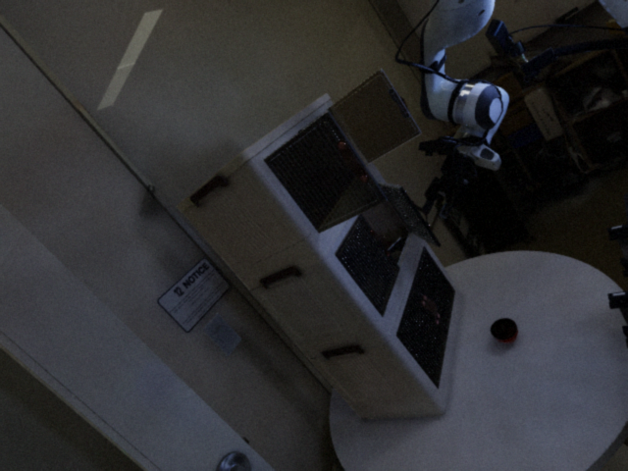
depth reading for the cabinet tier near [336, 165] (metres): 0.719
depth reading for the white storage cabinet near [422, 385] (metres): 0.921
depth reading for the surface at [425, 146] (metres): 0.934
depth reading for the dark pot lid near [500, 325] (metres): 1.009
depth reading for the surface at [226, 85] (metres): 1.452
